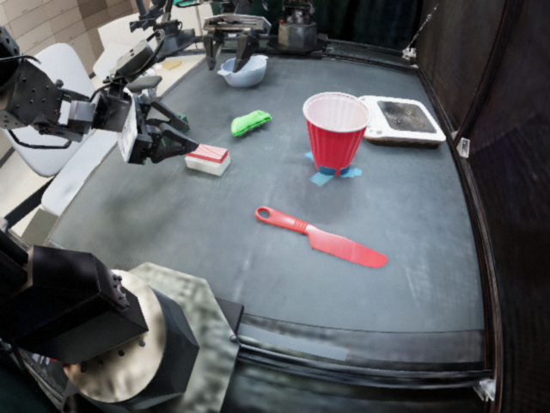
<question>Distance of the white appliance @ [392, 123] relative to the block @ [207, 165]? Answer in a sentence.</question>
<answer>Going straight from the block @ [207, 165] to the white appliance @ [392, 123] covers 357mm.</answer>
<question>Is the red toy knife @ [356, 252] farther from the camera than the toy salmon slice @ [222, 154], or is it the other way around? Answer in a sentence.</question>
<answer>Ranking the red toy knife @ [356, 252] and the toy salmon slice @ [222, 154] by depth, the farther comes out as the toy salmon slice.</answer>
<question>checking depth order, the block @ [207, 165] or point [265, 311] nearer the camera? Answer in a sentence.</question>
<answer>Between the block @ [207, 165] and point [265, 311], the one closer to the camera is point [265, 311].</answer>
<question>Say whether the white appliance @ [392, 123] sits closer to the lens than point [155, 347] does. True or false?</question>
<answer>false</answer>
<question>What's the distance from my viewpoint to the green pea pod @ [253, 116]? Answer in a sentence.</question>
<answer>From the look of it, the green pea pod @ [253, 116] is 479mm from the camera.</answer>
